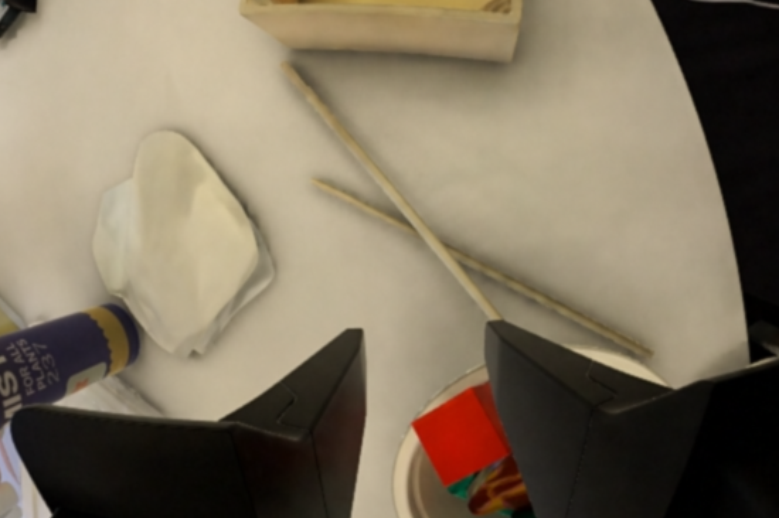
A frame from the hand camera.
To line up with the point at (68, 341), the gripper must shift left.
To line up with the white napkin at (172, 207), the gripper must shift left.
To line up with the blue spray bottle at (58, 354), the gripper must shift left.
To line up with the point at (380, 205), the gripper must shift left.
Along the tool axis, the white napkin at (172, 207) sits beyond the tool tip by 17 cm.
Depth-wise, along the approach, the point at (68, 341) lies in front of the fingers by 11 cm.
